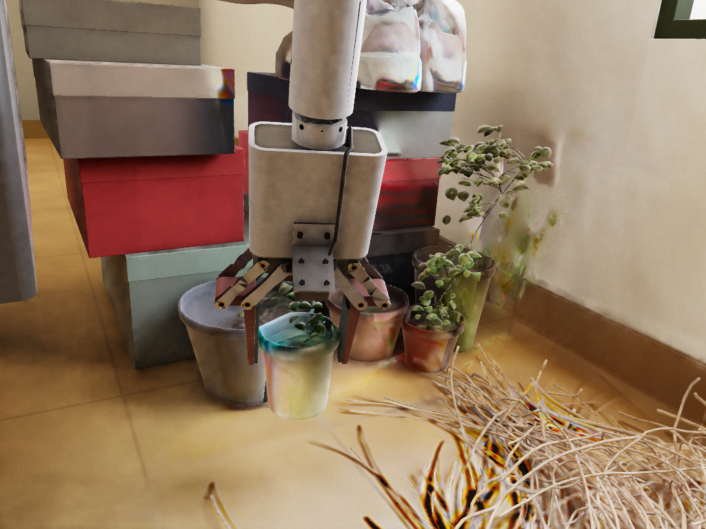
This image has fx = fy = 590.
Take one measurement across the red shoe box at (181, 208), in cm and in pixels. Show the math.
Actual size ≈ 21.6 cm
Edges: (71, 208), (243, 208)
Size in the image = 243 - 71 = 172 px
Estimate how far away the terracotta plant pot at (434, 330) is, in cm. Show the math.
Actual size ≈ 15.4 cm
Edges: (422, 371), (451, 249)
Size in the image = √((451 - 422)² + (371 - 249)²) = 125 px
Depth = focal length × actual size / size in the image = 590 × 15.4 / 125 = 72.7 cm
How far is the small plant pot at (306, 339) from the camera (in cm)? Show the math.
Actual size ≈ 9.1 cm
Edges: (299, 312), (299, 420)
Size in the image = 420 - 312 = 108 px
Depth = focal length × actual size / size in the image = 590 × 9.1 / 108 = 49.7 cm
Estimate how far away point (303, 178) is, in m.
0.37
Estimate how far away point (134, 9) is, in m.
0.60
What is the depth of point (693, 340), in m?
0.66
